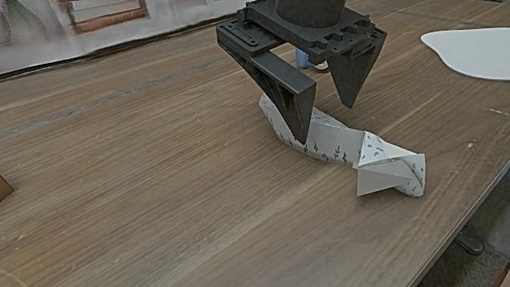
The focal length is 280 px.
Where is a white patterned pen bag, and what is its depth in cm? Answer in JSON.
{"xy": [345, 141], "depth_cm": 26.9}
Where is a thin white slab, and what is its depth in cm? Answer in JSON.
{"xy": [466, 47], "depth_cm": 50.1}
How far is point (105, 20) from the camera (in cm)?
60.0
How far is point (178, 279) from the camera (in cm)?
20.5
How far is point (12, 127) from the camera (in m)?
0.405
